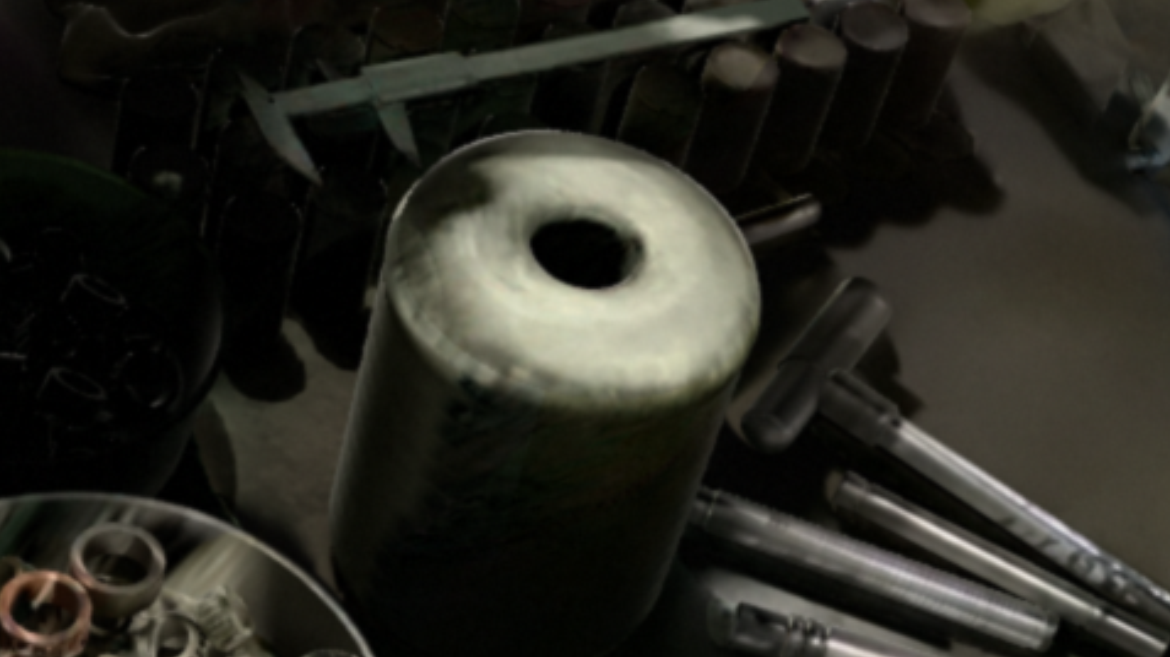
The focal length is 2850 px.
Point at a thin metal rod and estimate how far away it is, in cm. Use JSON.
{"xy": [1144, 641], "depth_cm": 149.1}
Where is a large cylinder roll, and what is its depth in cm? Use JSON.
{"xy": [508, 427], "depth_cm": 126.0}
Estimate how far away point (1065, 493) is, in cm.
157.1
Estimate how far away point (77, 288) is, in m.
1.421
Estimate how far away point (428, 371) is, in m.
1.265
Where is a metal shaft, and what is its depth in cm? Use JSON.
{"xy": [842, 655], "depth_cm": 142.6}
